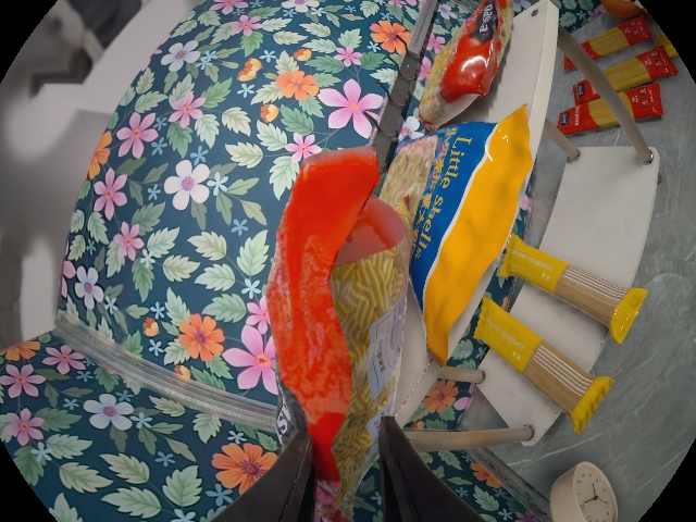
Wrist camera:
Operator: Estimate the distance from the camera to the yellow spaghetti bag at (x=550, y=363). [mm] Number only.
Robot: 285
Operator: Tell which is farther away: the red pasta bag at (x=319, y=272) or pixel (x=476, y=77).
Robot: pixel (x=476, y=77)
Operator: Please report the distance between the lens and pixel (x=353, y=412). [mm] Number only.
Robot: 96
